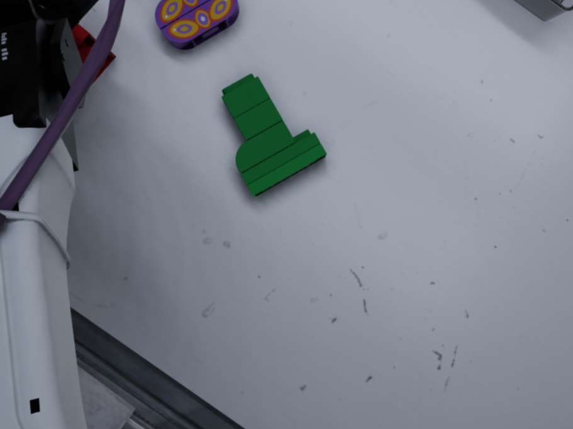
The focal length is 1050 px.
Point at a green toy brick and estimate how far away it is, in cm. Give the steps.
Location: (283, 137)
Edge pixels: (235, 161), (288, 130)
Apparent size = sqrt((288 - 235)**2 + (161 - 130)**2) = 61 px
Actual size ~ 4.6 cm
Distance = focal length * actual size / apparent size = 1050 * 4.6 / 61 = 79.2 cm
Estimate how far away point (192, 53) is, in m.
0.83
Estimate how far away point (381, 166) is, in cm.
82.5
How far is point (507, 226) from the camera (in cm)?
82.3
